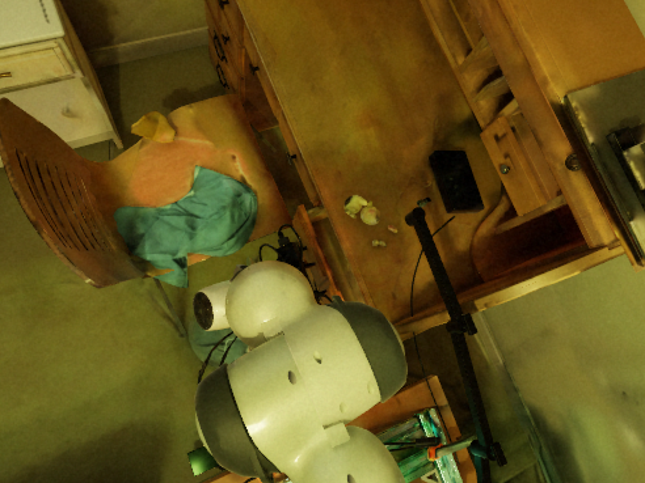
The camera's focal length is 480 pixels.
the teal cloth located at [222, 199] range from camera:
139.4 centimetres
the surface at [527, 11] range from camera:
79.3 centimetres
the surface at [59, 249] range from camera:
95.8 centimetres
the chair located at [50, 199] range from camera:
107.1 centimetres
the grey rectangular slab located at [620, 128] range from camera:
72.8 centimetres
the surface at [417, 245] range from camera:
111.3 centimetres
